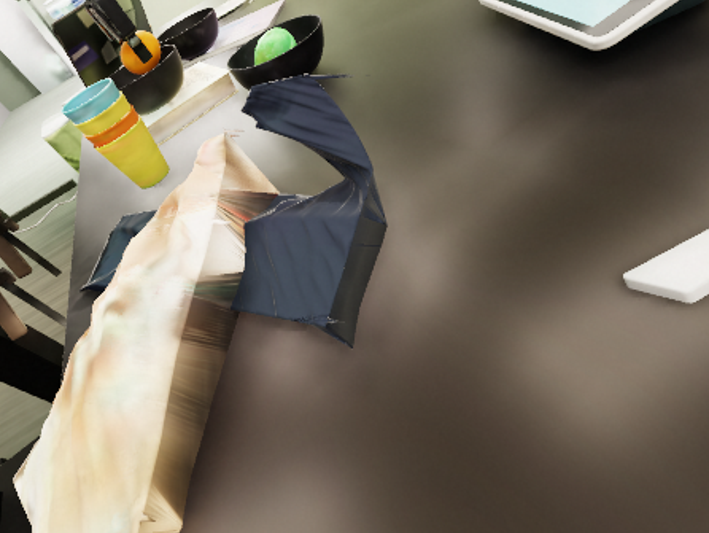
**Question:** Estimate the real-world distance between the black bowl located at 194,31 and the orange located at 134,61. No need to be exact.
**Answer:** Approx. 33 cm.

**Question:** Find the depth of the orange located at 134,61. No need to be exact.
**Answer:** Approx. 63 cm.

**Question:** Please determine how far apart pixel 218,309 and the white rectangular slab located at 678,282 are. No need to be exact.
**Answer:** Approx. 30 cm.

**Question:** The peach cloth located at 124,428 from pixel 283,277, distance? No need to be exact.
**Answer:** Approx. 15 cm.

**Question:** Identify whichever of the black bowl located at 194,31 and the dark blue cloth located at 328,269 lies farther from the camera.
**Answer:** The black bowl.

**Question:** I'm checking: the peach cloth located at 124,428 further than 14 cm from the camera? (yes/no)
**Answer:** Yes.

